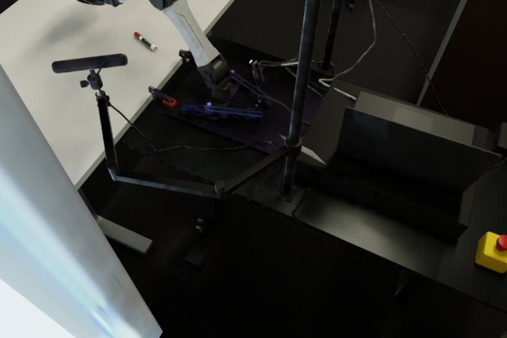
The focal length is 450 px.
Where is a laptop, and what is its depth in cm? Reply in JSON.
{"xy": [385, 133], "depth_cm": 106.6}
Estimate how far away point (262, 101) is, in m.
1.455
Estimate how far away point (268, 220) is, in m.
2.186
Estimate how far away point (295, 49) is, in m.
2.893
